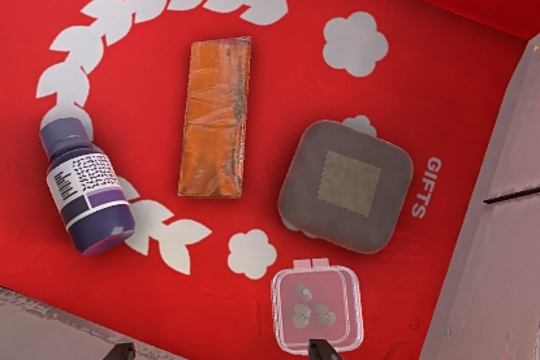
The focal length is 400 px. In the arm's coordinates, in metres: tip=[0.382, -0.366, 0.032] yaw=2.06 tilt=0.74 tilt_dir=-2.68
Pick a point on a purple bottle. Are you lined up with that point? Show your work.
Purple bottle: pixel (90, 230)
Where the gripper would land if lowered straight down: (221, 313)
Gap right in the image ≈ -0.052 m
Gap up in the image ≈ 0.037 m
Image right, in the arm's axes = (cos(yaw), sin(yaw)) = (cos(2.06), sin(2.06)) = (-0.470, 0.883)
Image up, in the arm's axes = (-sin(yaw), cos(yaw)) = (-0.883, -0.470)
Move = gap right × image right + gap up × image up = -0.052 × (-0.470, 0.883) + 0.037 × (-0.883, -0.470) = (-0.008, -0.063) m
Target = tip + move = (0.382, -0.366) + (-0.008, -0.063) = (0.374, -0.429) m
Distance to move = √((-0.008)² + (-0.063)²) = 0.064 m
Lined up (within 0.02 m)? 0.064 ≥ 0.02, so no
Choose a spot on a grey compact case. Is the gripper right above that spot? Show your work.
Grey compact case: pixel (351, 172)
Where the gripper would land if lowered straight down: (221, 313)
Gap right in the image ≈ 0.055 m
Gap up in the image ≈ 0.061 m
Image right, in the arm's axes = (cos(yaw), sin(yaw)) = (cos(2.06), sin(2.06)) = (-0.470, 0.883)
Image up, in the arm's axes = (-sin(yaw), cos(yaw)) = (-0.883, -0.470)
Move = gap right × image right + gap up × image up = 0.055 × (-0.470, 0.883) + 0.061 × (-0.883, -0.470) = (-0.080, 0.020) m
Target = tip + move = (0.382, -0.366) + (-0.080, 0.020) = (0.302, -0.346) m
Distance to move = √((-0.080)² + 0.020²) = 0.082 m
Lined up (within 0.02 m)? 0.082 ≥ 0.02, so no
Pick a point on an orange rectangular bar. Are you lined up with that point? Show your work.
Orange rectangular bar: pixel (211, 164)
Where the gripper would land if lowered straight down: (221, 313)
Gap right in the image ≈ -0.005 m
Gap up in the image ≈ 0.068 m
Image right, in the arm's axes = (cos(yaw), sin(yaw)) = (cos(2.06), sin(2.06)) = (-0.470, 0.883)
Image up, in the arm's axes = (-sin(yaw), cos(yaw)) = (-0.883, -0.470)
Move = gap right × image right + gap up × image up = -0.005 × (-0.470, 0.883) + 0.068 × (-0.883, -0.470) = (-0.058, -0.036) m
Target = tip + move = (0.382, -0.366) + (-0.058, -0.036) = (0.324, -0.402) m
Distance to move = √((-0.058)² + (-0.036)²) = 0.068 m
Lined up (within 0.02 m)? 0.068 ≥ 0.02, so no
